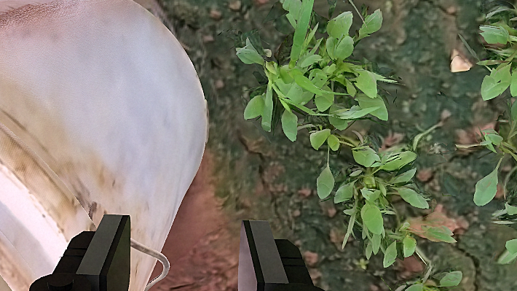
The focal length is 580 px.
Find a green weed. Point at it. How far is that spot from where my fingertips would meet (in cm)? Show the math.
Where the fingertips would meet: at (184, 260), depth ≈ 15.4 cm
Green weed: at (280, 17), depth ≈ 50.4 cm
Forward = object depth - fingertip depth = 50.4 - 15.4 = 35.0 cm
Right of the fingertips ≈ 8.7 cm
Down from the fingertips ≈ -14.2 cm
Total distance = √(forward² + right² + down²) = √(35.0² + 8.7² + (-14.2)²) = 38.8 cm
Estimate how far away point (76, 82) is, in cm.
31.3
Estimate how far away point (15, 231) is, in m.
0.23
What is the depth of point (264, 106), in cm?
49.9
